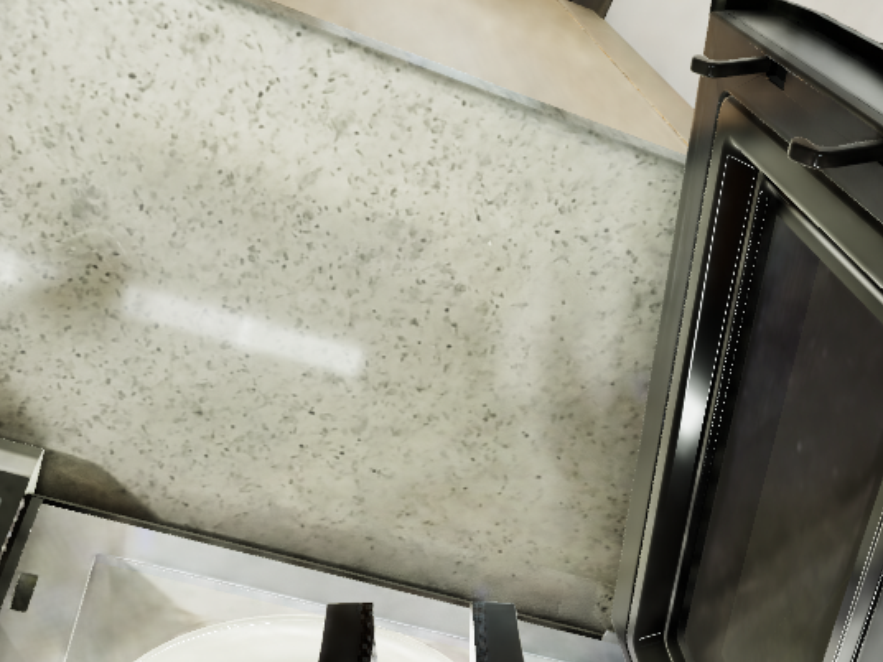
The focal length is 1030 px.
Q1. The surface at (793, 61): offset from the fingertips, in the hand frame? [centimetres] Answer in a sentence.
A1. The hand-frame displacement from the fingertips to the surface at (793, 61) is 14.0 centimetres right, 9.9 centimetres up and 26.4 centimetres forward.

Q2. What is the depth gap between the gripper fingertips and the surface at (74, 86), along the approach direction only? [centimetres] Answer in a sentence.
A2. The gripper's remaining advance to be level with the surface at (74, 86) is 35.7 centimetres.

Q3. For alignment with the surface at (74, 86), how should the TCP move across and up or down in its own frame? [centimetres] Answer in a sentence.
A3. Centering the claw on the surface at (74, 86) means moving it 15.8 centimetres left and 9.1 centimetres up.

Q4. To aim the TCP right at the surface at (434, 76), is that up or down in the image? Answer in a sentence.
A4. To face the surface at (434, 76) head-on, the arm should shift in its camera frame up.

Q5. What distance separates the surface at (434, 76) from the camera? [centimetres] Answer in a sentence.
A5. The depth of the surface at (434, 76) is 48.7 centimetres.

